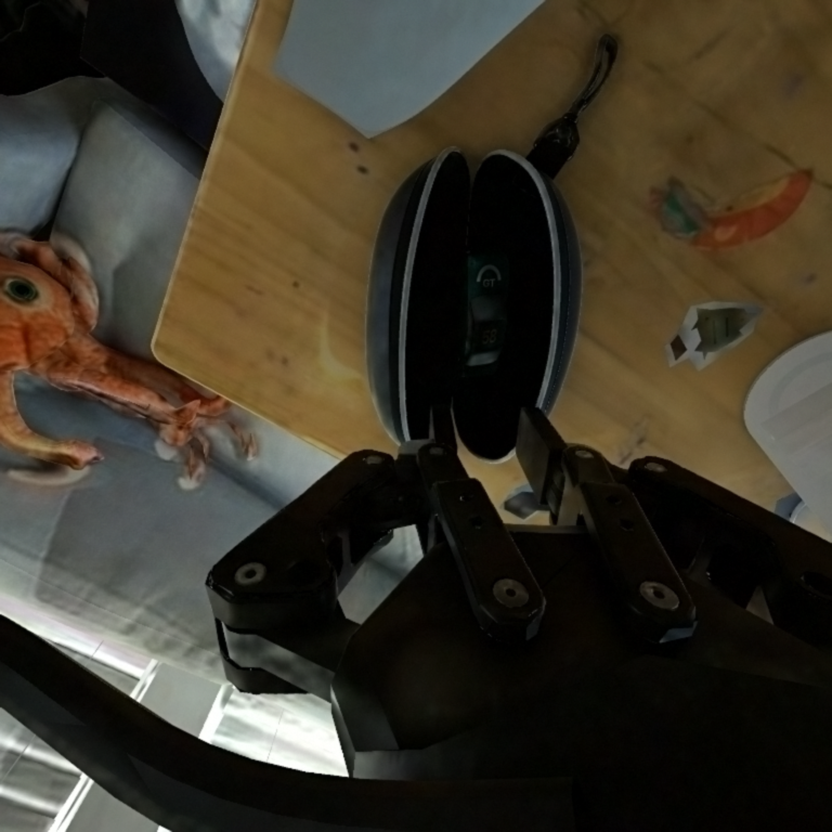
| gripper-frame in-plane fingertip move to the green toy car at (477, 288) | Right 0.006m and up 0.045m. |
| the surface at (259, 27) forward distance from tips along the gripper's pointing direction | 0.090m. |
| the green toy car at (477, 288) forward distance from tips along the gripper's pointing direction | 0.073m. |
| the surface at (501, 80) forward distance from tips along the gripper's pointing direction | 0.082m. |
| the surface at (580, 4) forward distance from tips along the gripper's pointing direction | 0.075m. |
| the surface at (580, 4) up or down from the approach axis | Up. |
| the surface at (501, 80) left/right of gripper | Right. |
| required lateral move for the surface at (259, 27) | Left. |
